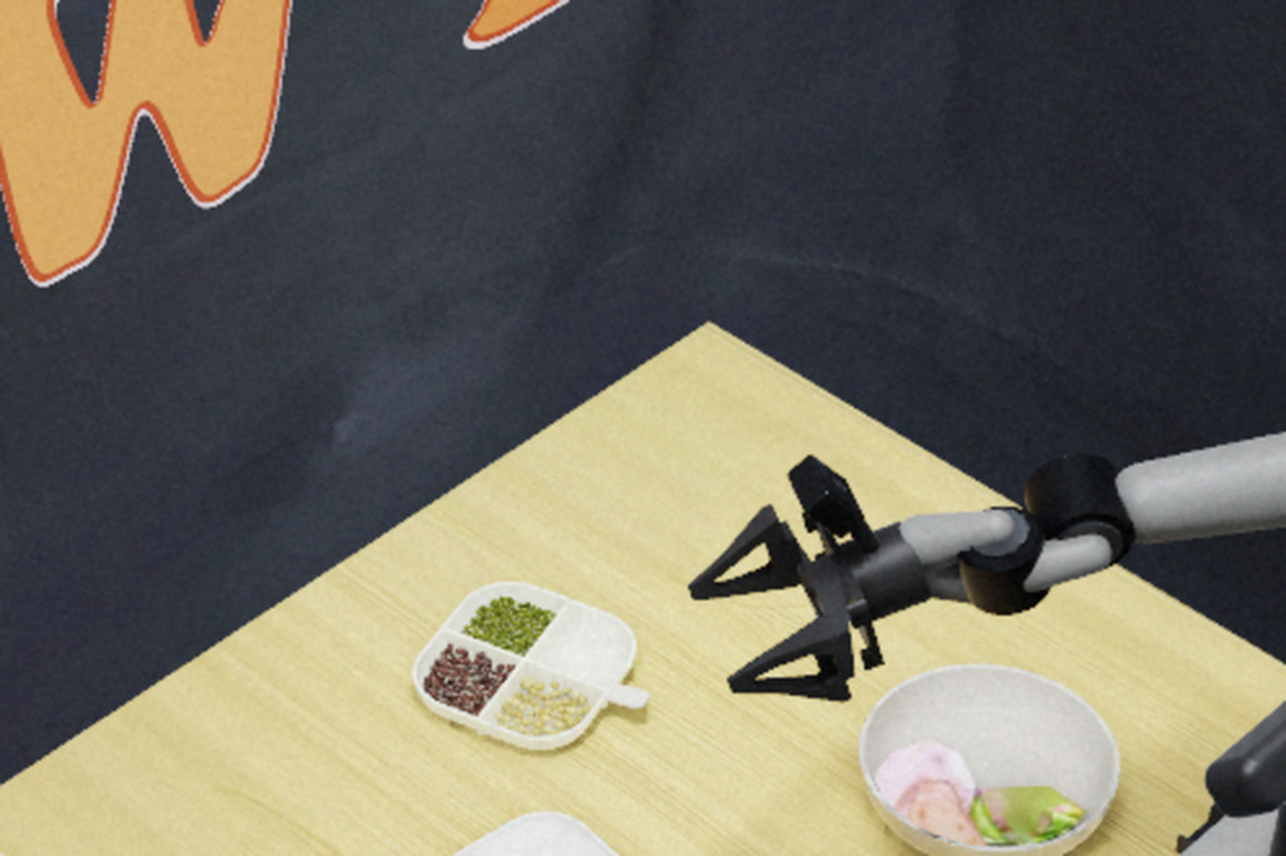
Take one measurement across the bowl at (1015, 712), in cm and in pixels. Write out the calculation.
Real size ≈ 19.6 cm
Edges: (859, 766), (1119, 766)
Apparent size = 1119 - 859 = 260 px
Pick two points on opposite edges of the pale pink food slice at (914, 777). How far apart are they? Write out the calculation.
Real size ≈ 7.4 cm
Edges: (874, 780), (970, 775)
Apparent size = sqrt((970 - 874)^2 + (780 - 775)^2) = 96 px
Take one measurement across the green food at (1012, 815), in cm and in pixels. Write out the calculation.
Real size ≈ 8.5 cm
Edges: (968, 815), (1081, 815)
Apparent size = 1081 - 968 = 113 px
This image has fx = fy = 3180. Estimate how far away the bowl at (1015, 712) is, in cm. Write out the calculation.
Depth = focal length * real size / apparent size = 3180 * 19.6 / 260 = 239.7 cm
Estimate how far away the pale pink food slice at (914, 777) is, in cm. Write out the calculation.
Depth = focal length * real size / apparent size = 3180 * 7.4 / 96 = 245.1 cm
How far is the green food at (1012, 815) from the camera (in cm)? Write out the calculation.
Depth = focal length * real size / apparent size = 3180 * 8.5 / 113 = 239.2 cm
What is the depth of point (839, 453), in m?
2.737
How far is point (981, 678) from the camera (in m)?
2.494
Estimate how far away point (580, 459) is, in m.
2.741
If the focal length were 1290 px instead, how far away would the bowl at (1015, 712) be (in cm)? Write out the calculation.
Depth = focal length * real size / apparent size = 1290 * 19.6 / 260 = 97.2 cm
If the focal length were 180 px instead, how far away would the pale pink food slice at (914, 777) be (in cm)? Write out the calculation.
Depth = focal length * real size / apparent size = 180 * 7.4 / 96 = 13.9 cm
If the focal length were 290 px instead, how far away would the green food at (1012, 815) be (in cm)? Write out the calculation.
Depth = focal length * real size / apparent size = 290 * 8.5 / 113 = 21.8 cm
